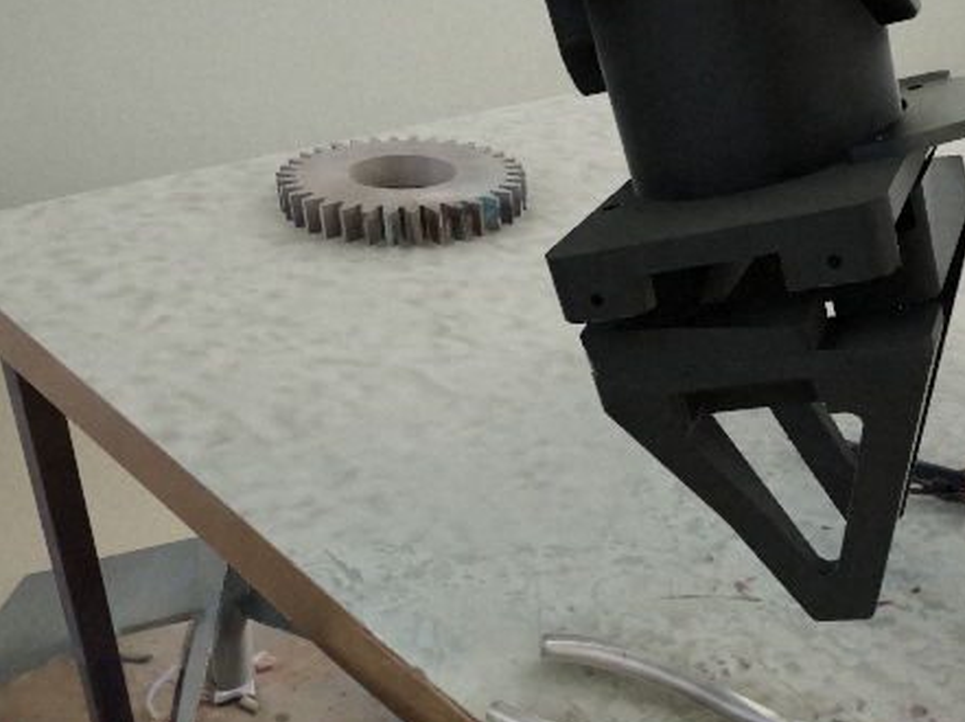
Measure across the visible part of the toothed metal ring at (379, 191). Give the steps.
Physical size ~ 13.4 cm
Edge pixels: (278, 191), (527, 191)
Apparent size = 527 - 278 = 249 px
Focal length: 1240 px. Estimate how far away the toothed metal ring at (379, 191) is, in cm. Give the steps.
Depth = focal length * physical size / apparent size = 1240 * 13.4 / 249 = 66.7 cm
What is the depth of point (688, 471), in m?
0.258
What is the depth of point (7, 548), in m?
1.728
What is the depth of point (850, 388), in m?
0.229
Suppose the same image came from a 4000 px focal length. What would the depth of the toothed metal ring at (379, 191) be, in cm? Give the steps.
Depth = focal length * physical size / apparent size = 4000 * 13.4 / 249 = 215.3 cm
